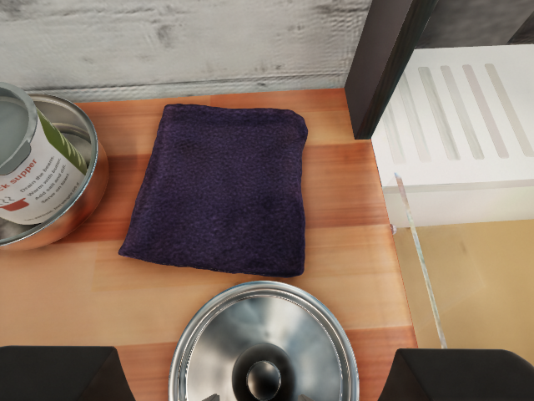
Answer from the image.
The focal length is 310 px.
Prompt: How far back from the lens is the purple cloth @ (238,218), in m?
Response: About 0.182 m

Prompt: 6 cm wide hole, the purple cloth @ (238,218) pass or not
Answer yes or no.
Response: No

